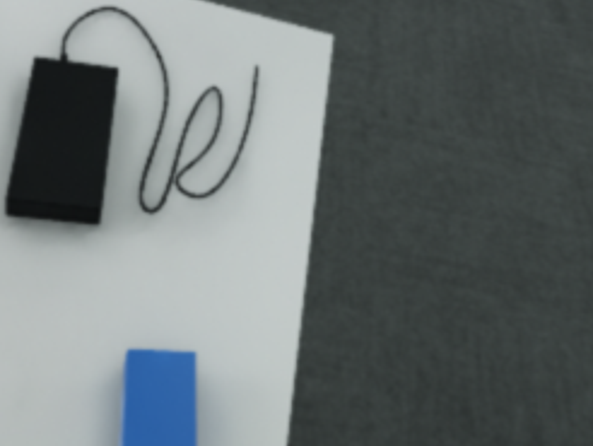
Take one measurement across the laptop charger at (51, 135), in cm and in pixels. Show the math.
Real size ≈ 8.9 cm
Endpoints: (19, 132), (110, 143)
Apparent size = sqrt((110 - 19)^2 + (143 - 132)^2) = 92 px
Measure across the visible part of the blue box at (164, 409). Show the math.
Real size ≈ 6.3 cm
Endpoints: (120, 409), (197, 409)
Apparent size = 197 - 120 = 77 px
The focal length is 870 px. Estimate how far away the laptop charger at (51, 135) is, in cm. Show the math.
Distance from the camera = focal length * real size / apparent size = 870 * 8.9 / 92 = 84.2 cm
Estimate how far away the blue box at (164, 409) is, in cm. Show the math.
Distance from the camera = focal length * real size / apparent size = 870 * 6.3 / 77 = 71.2 cm
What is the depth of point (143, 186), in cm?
87.7
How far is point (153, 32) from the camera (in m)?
1.03
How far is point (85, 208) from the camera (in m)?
0.82
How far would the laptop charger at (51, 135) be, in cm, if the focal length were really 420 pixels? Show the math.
Distance from the camera = focal length * real size / apparent size = 420 * 8.9 / 92 = 40.6 cm
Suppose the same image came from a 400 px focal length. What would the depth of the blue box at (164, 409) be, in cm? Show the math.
Distance from the camera = focal length * real size / apparent size = 400 * 6.3 / 77 = 32.7 cm
